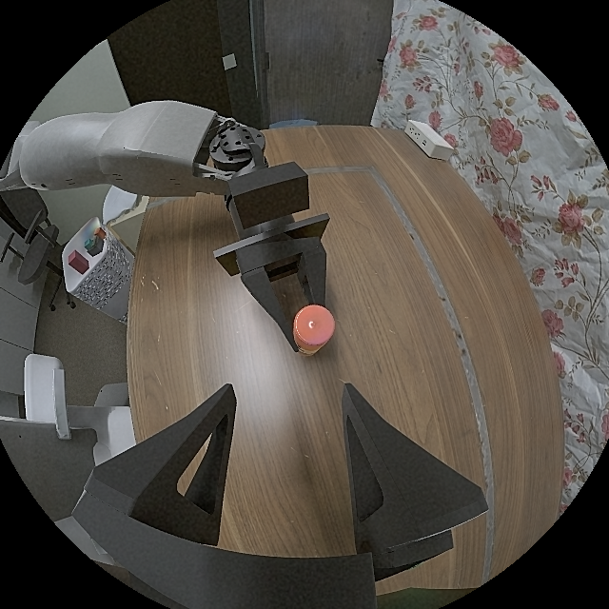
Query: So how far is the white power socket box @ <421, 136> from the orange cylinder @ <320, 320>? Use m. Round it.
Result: 0.61m
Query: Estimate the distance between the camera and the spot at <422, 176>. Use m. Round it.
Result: 0.40m
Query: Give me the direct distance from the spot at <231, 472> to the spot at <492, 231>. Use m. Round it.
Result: 0.62m
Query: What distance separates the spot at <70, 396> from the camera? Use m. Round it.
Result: 0.91m
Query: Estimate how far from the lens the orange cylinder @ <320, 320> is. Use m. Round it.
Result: 0.15m
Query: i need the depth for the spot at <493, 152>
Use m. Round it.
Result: 0.28m
